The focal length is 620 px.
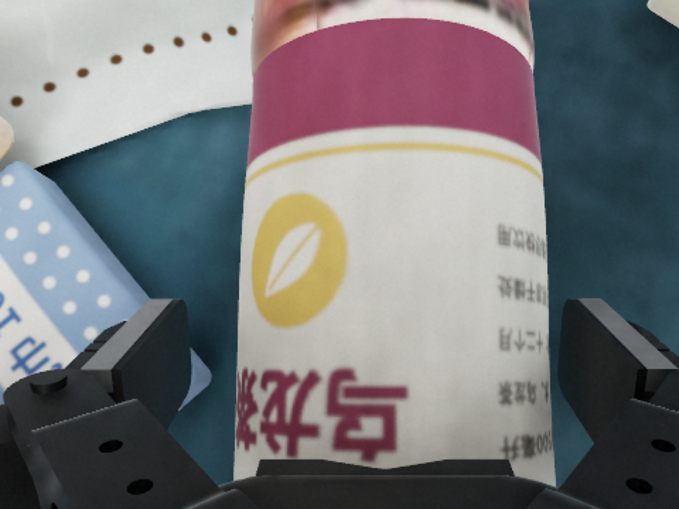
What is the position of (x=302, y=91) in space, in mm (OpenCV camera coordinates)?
(-7, -30, 115)

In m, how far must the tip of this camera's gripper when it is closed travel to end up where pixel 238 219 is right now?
0.06

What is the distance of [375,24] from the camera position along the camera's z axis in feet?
0.36

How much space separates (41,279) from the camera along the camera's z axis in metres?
0.15

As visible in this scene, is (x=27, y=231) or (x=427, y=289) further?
(x=27, y=231)

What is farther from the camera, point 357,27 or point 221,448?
point 221,448

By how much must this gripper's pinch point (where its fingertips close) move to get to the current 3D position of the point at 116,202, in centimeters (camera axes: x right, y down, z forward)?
(-7.0, -3.2, 3.3)

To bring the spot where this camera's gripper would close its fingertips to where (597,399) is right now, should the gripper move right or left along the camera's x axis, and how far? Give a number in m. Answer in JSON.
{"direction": "right", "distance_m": 0.040}

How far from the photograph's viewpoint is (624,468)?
2.47 inches

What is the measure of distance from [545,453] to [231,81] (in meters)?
0.13

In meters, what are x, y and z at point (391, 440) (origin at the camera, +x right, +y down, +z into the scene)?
(0.008, 0.029, 0.098)

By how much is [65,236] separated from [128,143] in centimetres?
3.8

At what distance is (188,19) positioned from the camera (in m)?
0.18

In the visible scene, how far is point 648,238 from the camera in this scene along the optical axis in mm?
168

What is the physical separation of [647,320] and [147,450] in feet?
0.46

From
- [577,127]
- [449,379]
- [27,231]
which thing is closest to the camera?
[449,379]

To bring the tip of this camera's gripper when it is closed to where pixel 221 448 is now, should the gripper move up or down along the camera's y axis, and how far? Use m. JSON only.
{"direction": "down", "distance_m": 0.032}

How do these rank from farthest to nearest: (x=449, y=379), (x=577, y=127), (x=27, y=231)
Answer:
(x=577, y=127) > (x=27, y=231) > (x=449, y=379)

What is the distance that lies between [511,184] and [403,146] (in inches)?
0.84

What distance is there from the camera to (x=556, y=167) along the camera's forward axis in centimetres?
17.3

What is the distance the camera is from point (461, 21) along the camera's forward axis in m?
0.11

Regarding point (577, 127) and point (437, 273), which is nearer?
point (437, 273)

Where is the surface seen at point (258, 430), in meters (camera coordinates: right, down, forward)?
(-0.014, 0.031, 0.110)

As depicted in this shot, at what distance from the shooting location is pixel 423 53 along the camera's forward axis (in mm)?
109

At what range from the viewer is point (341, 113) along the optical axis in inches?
4.31

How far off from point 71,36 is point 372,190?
11.3cm

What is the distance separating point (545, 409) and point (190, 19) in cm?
14.0
